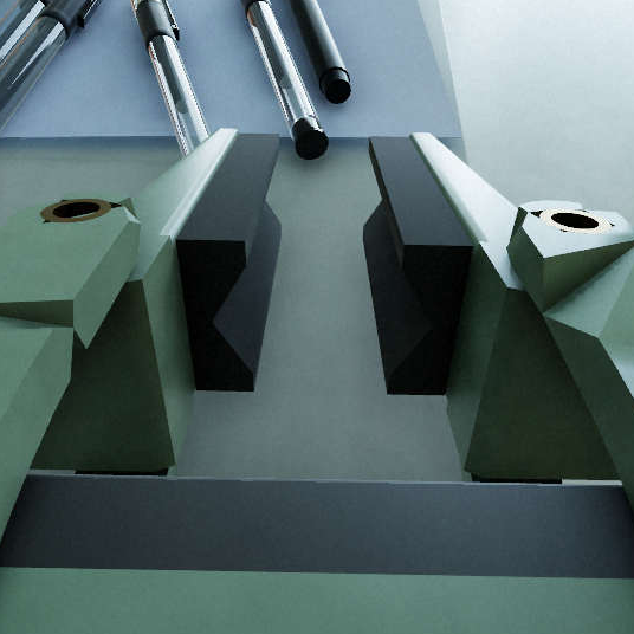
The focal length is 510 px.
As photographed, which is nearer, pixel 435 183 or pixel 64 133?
pixel 435 183

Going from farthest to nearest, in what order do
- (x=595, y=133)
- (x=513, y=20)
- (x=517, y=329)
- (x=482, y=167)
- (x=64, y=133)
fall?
(x=513, y=20) > (x=595, y=133) > (x=482, y=167) > (x=64, y=133) > (x=517, y=329)

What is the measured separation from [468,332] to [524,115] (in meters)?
1.13

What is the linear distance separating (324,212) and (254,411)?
0.06 m

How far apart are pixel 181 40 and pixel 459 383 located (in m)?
0.18

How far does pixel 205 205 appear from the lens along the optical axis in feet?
0.21

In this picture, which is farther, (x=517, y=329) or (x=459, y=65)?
(x=459, y=65)

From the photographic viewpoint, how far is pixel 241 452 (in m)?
0.10

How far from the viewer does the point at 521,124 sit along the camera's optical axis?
3.304 feet

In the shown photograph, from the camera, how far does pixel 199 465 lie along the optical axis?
9.4 cm

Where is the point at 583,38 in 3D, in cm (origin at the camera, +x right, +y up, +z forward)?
(66.0, 68.9, 124.7)

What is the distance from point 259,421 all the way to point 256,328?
0.03 meters

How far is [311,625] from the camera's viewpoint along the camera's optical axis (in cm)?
2.1

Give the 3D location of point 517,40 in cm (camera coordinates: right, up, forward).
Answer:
(49.0, 67.5, 123.4)

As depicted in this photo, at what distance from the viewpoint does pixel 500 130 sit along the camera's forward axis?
993 mm

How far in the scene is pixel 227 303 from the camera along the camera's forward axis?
0.07 metres

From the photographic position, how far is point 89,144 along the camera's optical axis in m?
0.15

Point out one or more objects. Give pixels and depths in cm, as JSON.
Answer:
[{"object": "clear pen", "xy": [303, 108], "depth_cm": 14.6}, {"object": "black pen", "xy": [323, 58], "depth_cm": 16.5}]
